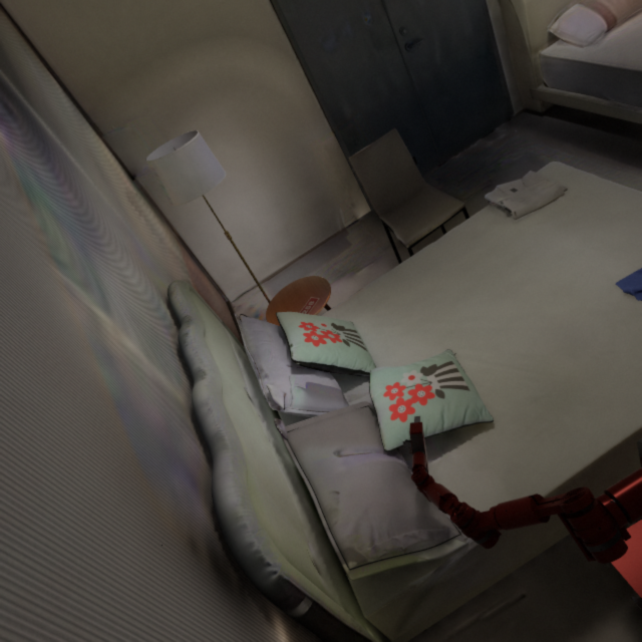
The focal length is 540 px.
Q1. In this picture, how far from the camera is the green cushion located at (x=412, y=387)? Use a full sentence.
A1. Along the camera's viewing axis, the green cushion located at (x=412, y=387) is 2.09 m out.

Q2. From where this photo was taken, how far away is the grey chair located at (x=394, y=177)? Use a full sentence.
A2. From the look of it, the grey chair located at (x=394, y=177) is 3.47 m from the camera.

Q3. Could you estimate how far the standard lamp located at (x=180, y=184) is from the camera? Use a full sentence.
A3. The standard lamp located at (x=180, y=184) sits 3.06 m from the camera.

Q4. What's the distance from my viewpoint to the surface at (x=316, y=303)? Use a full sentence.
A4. From where the picture was taken, the surface at (x=316, y=303) is about 3.23 m away.

